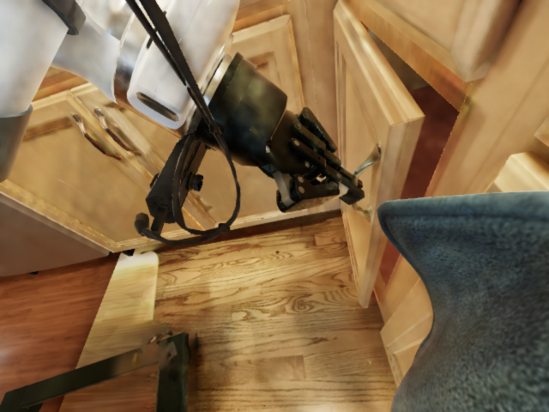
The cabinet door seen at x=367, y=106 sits 22.4 centimetres from the camera.
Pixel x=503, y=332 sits 8.9 centimetres from the camera.
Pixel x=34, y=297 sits 108.0 centimetres from the camera.
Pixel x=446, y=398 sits 10.4 centimetres from the camera.
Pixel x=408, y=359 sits 38.3 centimetres from the camera.
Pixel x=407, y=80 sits 106.0 centimetres from the camera.
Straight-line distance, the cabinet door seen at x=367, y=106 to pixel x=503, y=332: 20.1 centimetres.
